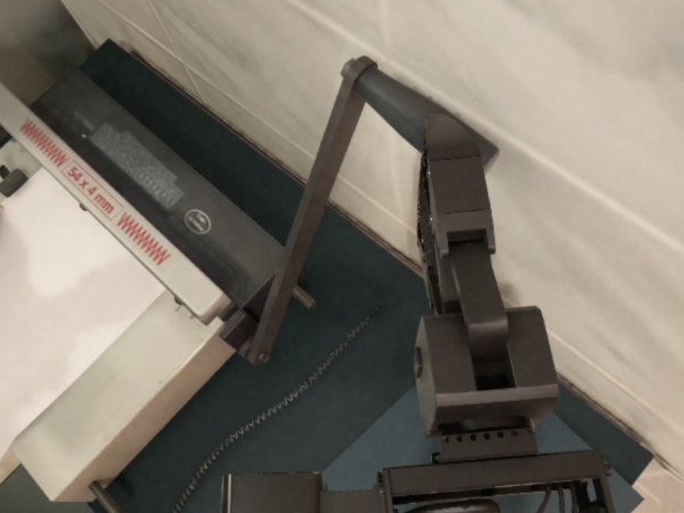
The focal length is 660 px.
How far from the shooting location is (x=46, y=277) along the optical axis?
26.02 inches

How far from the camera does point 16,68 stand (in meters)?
1.006

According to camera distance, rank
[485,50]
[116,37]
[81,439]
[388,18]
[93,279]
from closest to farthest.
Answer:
[485,50] → [388,18] → [81,439] → [93,279] → [116,37]

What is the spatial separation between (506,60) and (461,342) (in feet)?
0.470

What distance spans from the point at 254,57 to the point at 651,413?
0.466 meters

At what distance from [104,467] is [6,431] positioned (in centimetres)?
9.8

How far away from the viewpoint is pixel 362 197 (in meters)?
0.685

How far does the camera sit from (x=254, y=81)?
638 mm

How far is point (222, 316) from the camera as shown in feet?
1.996

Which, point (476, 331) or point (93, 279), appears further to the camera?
point (93, 279)

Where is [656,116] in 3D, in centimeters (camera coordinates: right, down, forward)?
(13.5, -6.0, 29.0)

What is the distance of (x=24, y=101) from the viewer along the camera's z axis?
105.5cm

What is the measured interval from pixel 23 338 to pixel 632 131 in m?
0.577

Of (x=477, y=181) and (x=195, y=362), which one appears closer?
(x=477, y=181)

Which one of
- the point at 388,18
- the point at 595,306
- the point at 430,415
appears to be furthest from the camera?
the point at 595,306

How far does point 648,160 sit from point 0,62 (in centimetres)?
97.2

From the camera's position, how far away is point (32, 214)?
0.689 metres

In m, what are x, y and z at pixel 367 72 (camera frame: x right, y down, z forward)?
(0.015, -0.112, 0.401)

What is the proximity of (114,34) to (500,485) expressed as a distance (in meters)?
0.847

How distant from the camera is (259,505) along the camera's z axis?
0.942 feet

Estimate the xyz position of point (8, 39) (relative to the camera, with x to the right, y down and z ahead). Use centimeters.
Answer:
(-50.2, -32.6, 96.7)

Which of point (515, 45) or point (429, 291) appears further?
point (429, 291)

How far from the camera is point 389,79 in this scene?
39.9 cm
